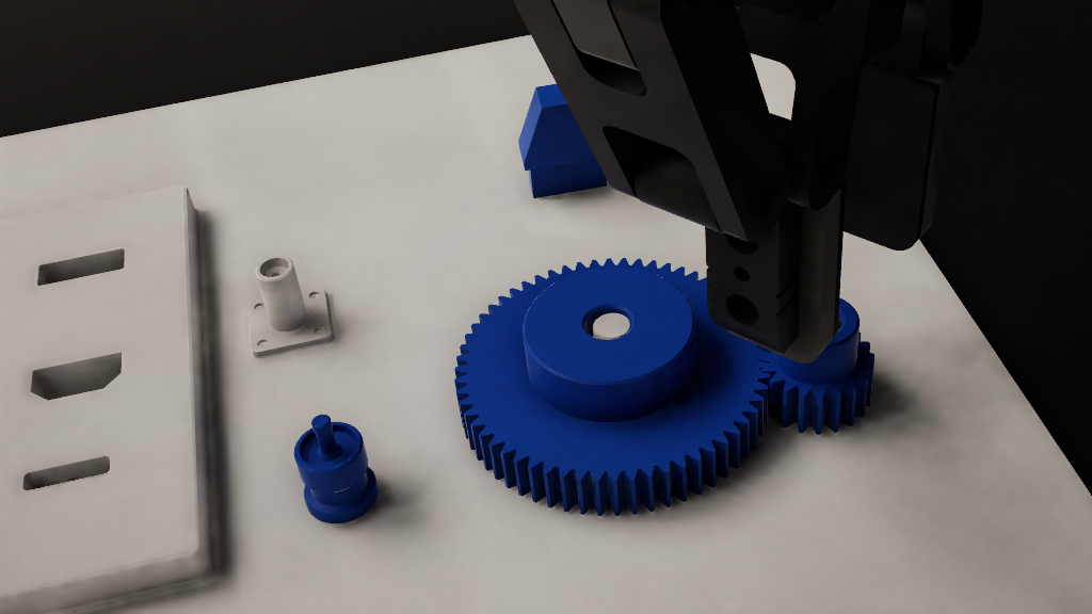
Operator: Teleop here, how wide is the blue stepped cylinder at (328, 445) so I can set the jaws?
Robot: About 1.3 cm
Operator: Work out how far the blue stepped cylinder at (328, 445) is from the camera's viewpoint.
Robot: About 26.0 cm
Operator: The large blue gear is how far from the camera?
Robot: About 26.9 cm
